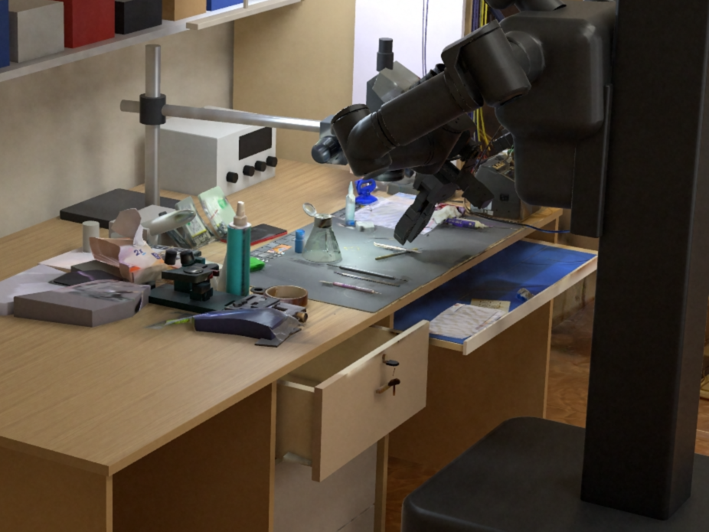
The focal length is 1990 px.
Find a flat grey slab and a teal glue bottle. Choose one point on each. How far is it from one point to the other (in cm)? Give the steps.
Flat grey slab: pixel (85, 301), depth ~ 366.4 cm
Teal glue bottle: pixel (242, 234), depth ~ 377.1 cm
Offset in the image plane ~ 31.1 cm
Depth offset = 377.1 - 366.4 = 10.7 cm
Distance = sqrt(offset in the image plane**2 + depth offset**2) = sqrt(31.1**2 + 10.7**2) = 32.9 cm
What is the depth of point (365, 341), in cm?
385.8
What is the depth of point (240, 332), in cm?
361.4
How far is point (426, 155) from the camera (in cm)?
384.1
